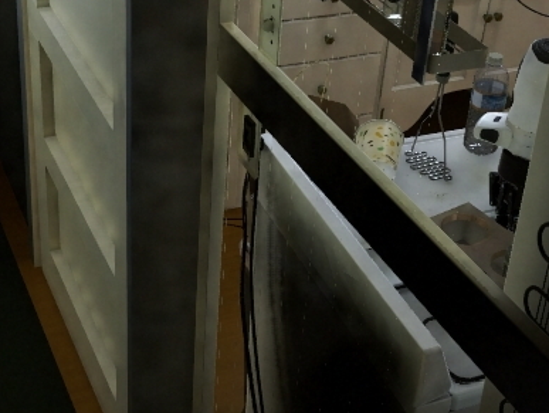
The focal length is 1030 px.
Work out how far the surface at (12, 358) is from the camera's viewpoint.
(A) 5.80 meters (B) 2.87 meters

B

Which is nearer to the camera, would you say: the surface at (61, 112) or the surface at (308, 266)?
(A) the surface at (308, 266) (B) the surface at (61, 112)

A

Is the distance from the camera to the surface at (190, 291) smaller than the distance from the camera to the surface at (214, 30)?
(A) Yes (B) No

B

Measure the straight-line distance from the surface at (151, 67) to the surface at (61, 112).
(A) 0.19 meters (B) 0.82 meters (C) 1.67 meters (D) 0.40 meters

B

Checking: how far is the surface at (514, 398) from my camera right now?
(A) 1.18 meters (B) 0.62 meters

A

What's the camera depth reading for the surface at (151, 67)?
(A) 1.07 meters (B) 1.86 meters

B

